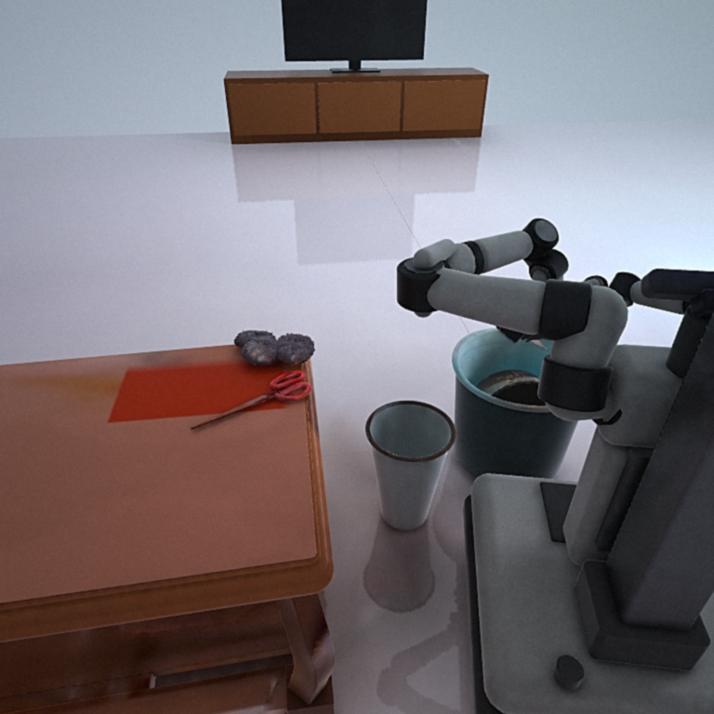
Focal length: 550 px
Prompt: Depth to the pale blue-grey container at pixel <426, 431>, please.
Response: roughly 1.29 m

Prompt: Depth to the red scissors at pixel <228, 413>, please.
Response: roughly 0.96 m

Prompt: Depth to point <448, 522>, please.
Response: roughly 1.33 m

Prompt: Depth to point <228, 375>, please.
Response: roughly 1.07 m

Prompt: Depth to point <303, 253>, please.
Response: roughly 2.65 m

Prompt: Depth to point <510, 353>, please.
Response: roughly 1.51 m

